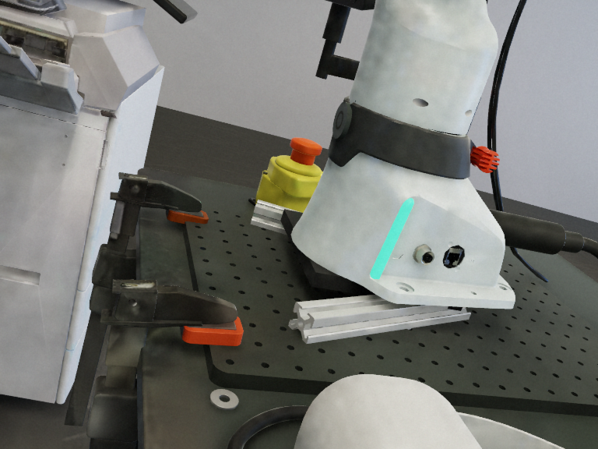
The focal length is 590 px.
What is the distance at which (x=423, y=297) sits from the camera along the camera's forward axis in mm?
507

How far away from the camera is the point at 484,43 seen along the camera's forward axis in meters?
0.47

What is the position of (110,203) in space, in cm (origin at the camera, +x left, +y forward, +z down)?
(43.3, 136.3, -4.9)

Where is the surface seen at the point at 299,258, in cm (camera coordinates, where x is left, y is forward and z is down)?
(0.0, 55.8, 3.2)

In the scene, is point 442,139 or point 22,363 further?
point 22,363

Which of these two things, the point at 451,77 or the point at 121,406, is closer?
the point at 121,406

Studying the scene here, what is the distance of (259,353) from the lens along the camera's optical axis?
1.391 feet

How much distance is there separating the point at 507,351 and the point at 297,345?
218 millimetres

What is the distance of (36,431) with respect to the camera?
1.39m

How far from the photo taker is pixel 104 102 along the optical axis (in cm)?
115.8

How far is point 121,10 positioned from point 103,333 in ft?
3.05

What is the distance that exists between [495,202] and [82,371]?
493mm

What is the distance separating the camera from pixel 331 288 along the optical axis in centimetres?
51.8

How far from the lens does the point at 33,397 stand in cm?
140.8

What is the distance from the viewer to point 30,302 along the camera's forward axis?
1.32 metres

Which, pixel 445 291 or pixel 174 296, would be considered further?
pixel 445 291

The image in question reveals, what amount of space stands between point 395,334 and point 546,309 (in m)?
0.26
